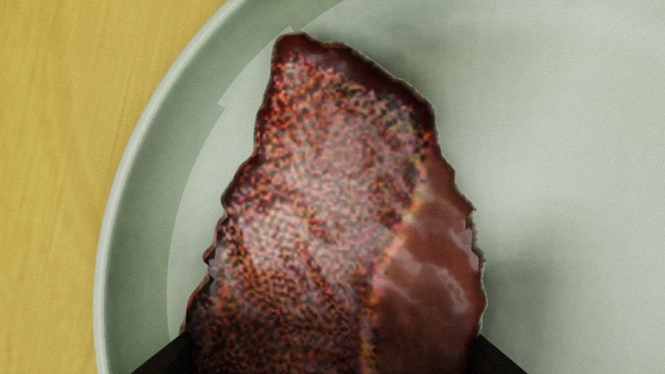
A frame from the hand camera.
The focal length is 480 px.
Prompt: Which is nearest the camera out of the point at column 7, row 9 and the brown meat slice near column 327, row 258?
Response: the brown meat slice near column 327, row 258

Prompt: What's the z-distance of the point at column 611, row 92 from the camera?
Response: about 12.8 centimetres

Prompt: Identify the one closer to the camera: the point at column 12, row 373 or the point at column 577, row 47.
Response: the point at column 577, row 47

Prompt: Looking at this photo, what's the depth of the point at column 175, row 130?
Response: about 12.2 centimetres

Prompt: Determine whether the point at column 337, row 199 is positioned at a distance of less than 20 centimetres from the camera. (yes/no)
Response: yes

